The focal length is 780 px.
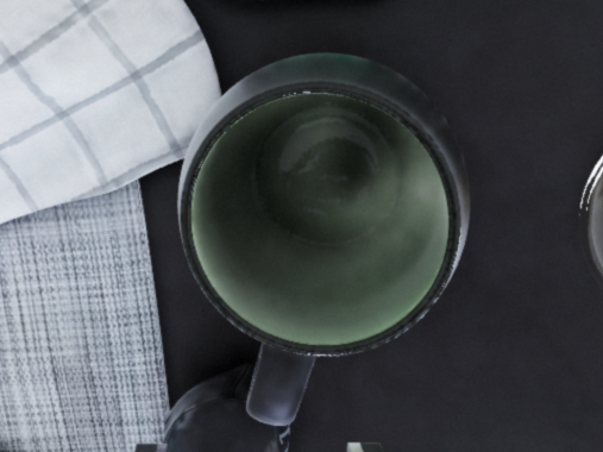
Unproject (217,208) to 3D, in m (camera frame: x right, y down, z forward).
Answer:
(-0.036, -0.008, 0.324)

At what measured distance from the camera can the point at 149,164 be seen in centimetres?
34.4

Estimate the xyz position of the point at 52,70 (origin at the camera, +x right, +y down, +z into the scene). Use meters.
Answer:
(-0.100, -0.062, 0.302)

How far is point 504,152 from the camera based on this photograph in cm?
34.5

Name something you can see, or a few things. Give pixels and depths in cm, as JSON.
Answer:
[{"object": "black mug", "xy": [313, 227], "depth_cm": 34.9}]

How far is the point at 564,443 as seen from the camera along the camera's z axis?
370mm

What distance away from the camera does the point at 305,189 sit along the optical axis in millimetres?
346

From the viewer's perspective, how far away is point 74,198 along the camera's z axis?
1.140 feet

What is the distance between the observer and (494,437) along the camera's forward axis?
0.372 metres

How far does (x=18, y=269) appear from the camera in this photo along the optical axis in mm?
368

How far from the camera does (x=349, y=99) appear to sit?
0.333m
